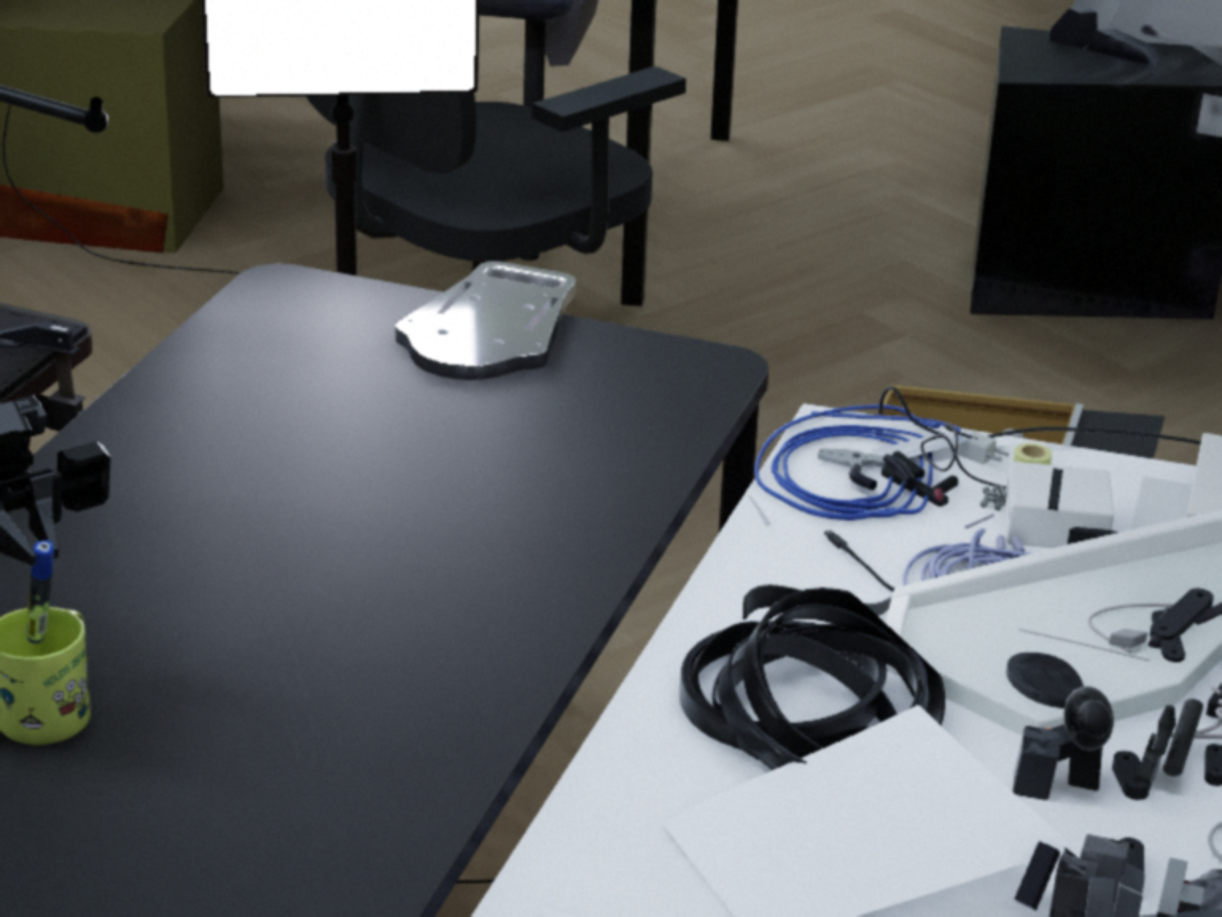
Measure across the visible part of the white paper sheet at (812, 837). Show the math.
Real size ≈ 27.5 cm
Edge pixels: (703, 876), (994, 775)
Size in the image = √((994 - 703)² + (876 - 775)²) = 308 px
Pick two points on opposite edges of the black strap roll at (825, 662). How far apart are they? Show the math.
Real size ≈ 23.0 cm
Edge pixels: (680, 703), (905, 640)
Size in the image = √((905 - 680)² + (703 - 640)²) = 234 px
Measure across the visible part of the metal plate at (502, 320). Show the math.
Real size ≈ 17.5 cm
Edge pixels: (416, 310), (556, 333)
Size in the image = √((556 - 416)² + (333 - 310)²) = 142 px
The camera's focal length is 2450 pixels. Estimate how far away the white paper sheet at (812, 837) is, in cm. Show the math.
Depth = focal length · real size / size in the image = 2450 · 27.5 / 308 = 218.8 cm
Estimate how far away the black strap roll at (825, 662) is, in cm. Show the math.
Depth = focal length · real size / size in the image = 2450 · 23.0 / 234 = 240.8 cm
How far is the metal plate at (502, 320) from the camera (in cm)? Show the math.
Depth = focal length · real size / size in the image = 2450 · 17.5 / 142 = 301.9 cm
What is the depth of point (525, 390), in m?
2.834
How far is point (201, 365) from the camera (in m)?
2.863
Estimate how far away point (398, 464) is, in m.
2.677
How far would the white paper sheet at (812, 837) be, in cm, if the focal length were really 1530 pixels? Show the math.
Depth = focal length · real size / size in the image = 1530 · 27.5 / 308 = 136.6 cm
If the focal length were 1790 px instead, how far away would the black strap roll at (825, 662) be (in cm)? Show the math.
Depth = focal length · real size / size in the image = 1790 · 23.0 / 234 = 175.9 cm
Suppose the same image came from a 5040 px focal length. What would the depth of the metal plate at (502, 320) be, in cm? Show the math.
Depth = focal length · real size / size in the image = 5040 · 17.5 / 142 = 621.1 cm
